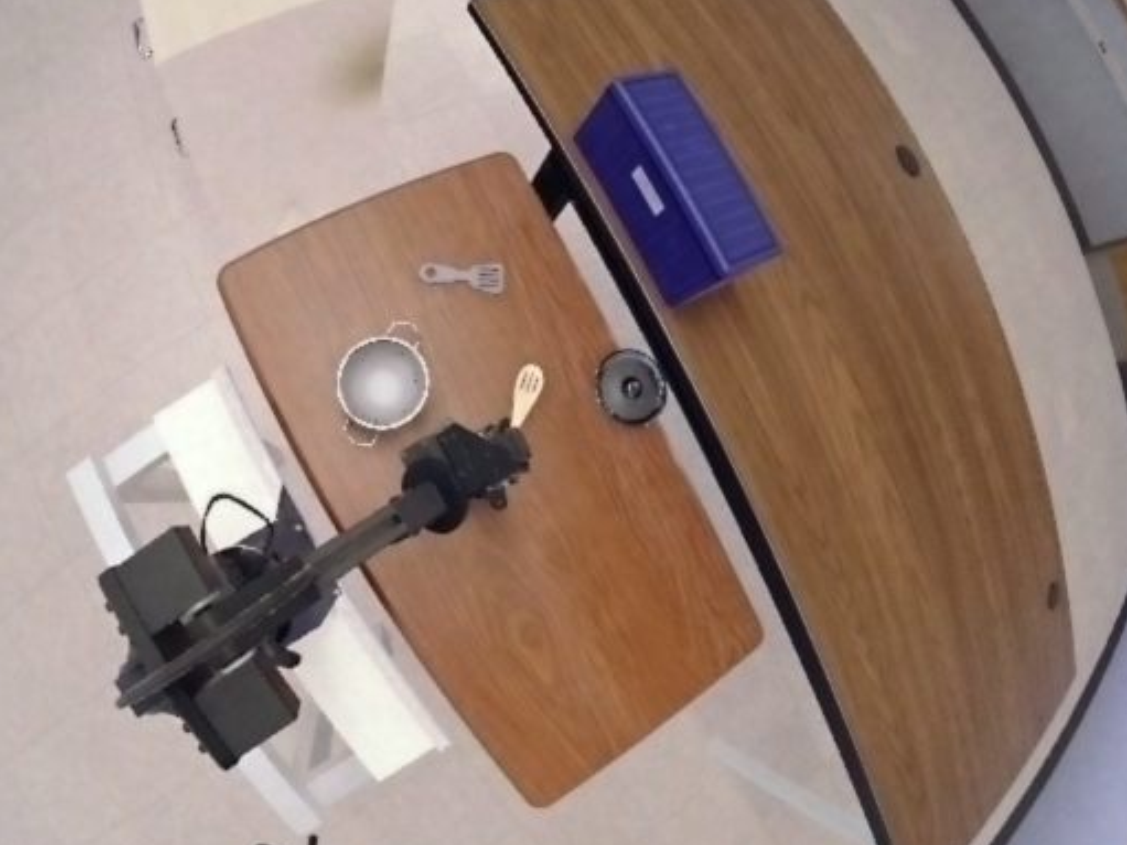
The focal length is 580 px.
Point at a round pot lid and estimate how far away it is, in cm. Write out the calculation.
Pixel: (642, 389)
Endpoints: (631, 348), (631, 427)
Span in the image = 427 − 348 = 79 px
True span ≈ 9.9 cm
Distance from the camera = focal length × true span / span in the image = 580 × 9.9 / 79 = 72.7 cm
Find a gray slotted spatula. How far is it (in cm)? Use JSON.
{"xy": [446, 274], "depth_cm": 60.8}
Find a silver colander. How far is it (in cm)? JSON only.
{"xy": [369, 389], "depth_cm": 56.7}
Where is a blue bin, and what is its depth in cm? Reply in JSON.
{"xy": [631, 122], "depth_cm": 48.3}
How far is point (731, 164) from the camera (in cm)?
51.6
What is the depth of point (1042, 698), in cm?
100.0
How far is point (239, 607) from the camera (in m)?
0.218
